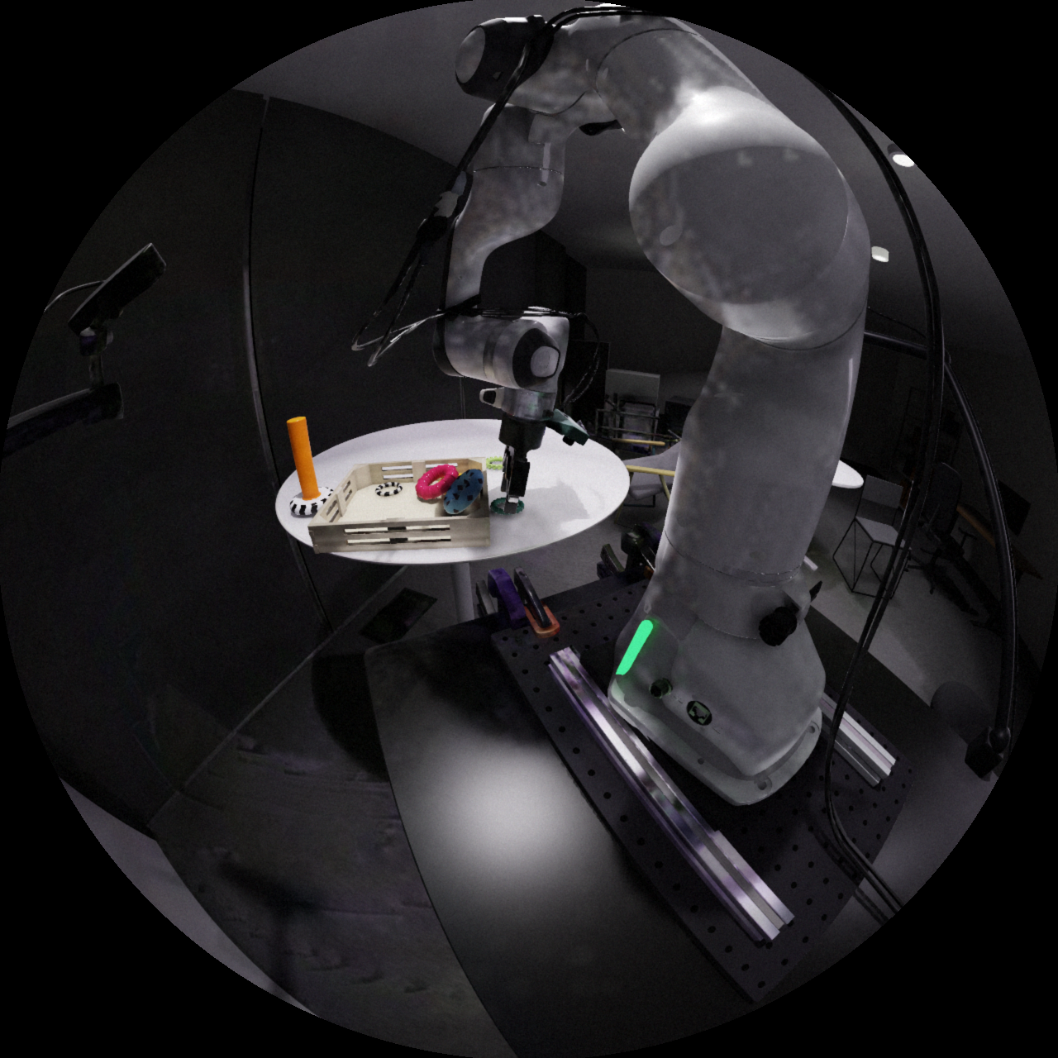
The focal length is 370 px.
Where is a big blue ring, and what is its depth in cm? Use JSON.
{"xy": [466, 496], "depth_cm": 61.7}
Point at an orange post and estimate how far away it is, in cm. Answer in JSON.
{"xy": [302, 446], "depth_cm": 60.6}
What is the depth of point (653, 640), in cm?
25.0
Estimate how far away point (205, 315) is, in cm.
74.3
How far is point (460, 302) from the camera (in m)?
0.439
